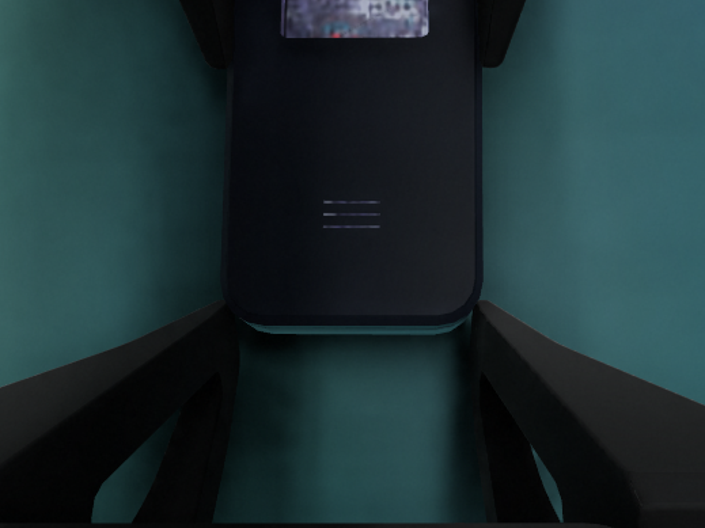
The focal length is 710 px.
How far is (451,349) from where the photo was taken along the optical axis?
137mm

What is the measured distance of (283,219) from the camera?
12.7 cm

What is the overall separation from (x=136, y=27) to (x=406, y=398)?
0.10 meters

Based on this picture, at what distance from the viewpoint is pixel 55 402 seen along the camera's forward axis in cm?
7.4

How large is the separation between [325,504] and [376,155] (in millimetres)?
65

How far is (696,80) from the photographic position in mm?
148

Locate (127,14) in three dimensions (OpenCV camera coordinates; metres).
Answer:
(-0.048, -0.054, 0.158)

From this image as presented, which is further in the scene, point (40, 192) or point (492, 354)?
point (40, 192)

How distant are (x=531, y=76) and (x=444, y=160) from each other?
3.7 cm

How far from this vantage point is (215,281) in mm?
142

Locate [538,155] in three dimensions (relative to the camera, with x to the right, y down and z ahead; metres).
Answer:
(0.038, -0.022, 0.146)

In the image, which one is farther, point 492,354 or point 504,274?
point 504,274

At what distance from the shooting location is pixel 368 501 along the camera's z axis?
13.1 cm

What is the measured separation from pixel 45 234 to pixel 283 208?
0.173 ft

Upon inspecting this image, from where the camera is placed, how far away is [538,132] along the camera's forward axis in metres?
0.15

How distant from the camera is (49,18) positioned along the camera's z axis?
0.16 m

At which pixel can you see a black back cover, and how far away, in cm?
[322, 88], 13.3 cm

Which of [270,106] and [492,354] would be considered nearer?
[492,354]
